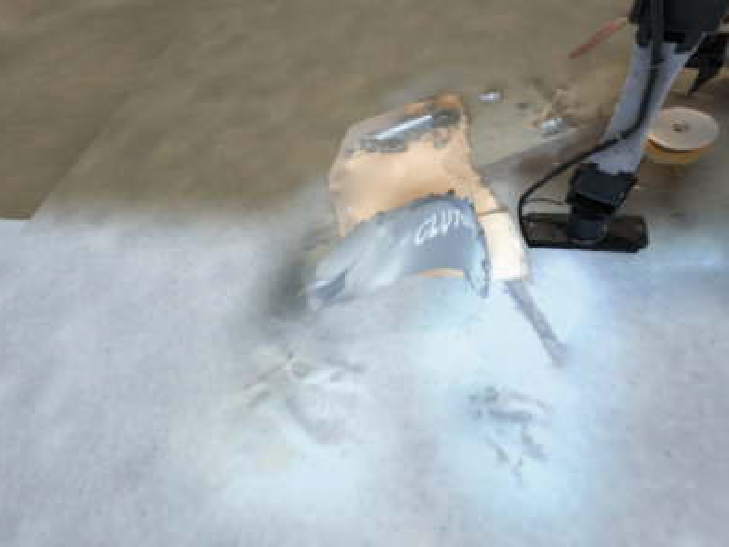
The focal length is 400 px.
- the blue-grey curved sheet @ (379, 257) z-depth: 750 millimetres.
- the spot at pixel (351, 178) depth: 1000 millimetres.
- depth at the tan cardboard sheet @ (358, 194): 963 millimetres.
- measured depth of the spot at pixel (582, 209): 713 millimetres.
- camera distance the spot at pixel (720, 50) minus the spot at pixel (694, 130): -126 millimetres.
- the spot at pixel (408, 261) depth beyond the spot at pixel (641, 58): 193 millimetres.
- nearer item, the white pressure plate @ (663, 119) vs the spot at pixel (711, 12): The spot at pixel (711, 12).
